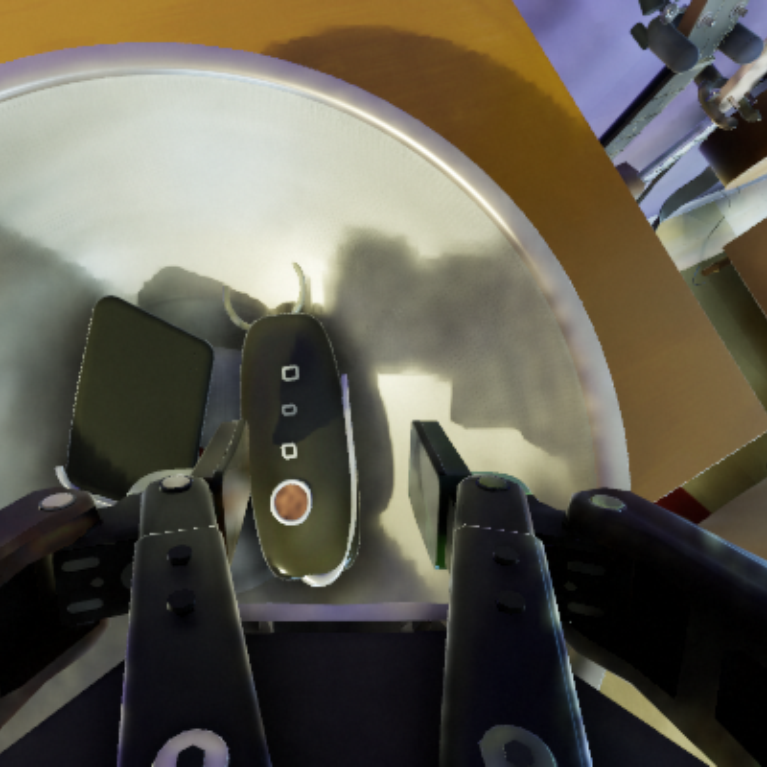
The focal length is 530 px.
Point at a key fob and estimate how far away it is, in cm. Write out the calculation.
Pixel: (284, 495)
Edges: (281, 314), (319, 586)
Apparent size = √((319 - 281)² + (586 - 314)²) = 275 px
Real size ≈ 8.5 cm
Distance from the camera = focal length × real size / apparent size = 530 × 8.5 / 275 = 16.4 cm
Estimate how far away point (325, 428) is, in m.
0.165
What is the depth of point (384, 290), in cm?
17.8
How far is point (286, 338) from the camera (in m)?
0.173
